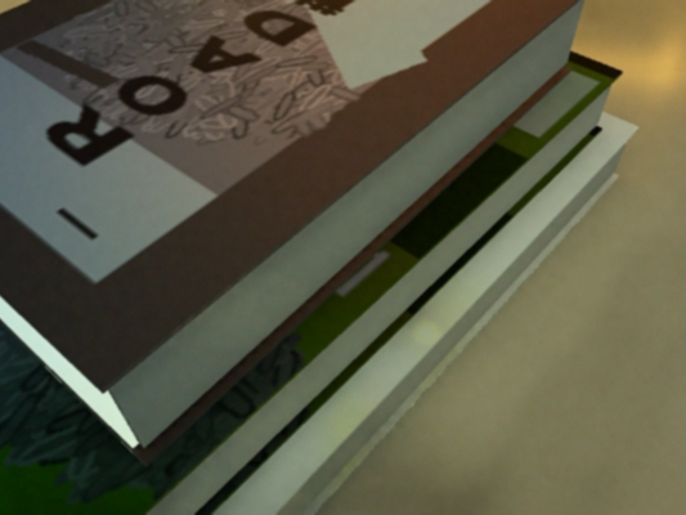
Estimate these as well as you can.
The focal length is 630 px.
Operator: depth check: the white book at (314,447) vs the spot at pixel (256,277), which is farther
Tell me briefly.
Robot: That's the white book at (314,447).
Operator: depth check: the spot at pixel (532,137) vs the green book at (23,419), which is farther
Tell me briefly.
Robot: That's the spot at pixel (532,137).
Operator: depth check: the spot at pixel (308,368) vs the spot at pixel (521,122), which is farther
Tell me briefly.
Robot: That's the spot at pixel (521,122).
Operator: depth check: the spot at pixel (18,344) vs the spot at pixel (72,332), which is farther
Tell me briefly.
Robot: That's the spot at pixel (18,344).
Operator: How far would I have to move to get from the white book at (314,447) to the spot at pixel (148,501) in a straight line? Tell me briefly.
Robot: Just about 2.1 in.
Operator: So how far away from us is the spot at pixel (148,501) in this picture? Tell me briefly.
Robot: Its depth is about 5.7 in.
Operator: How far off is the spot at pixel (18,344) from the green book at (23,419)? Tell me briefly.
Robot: About 0.9 in.
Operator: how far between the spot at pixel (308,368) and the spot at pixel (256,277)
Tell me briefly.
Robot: About 1.5 in, straight-line.
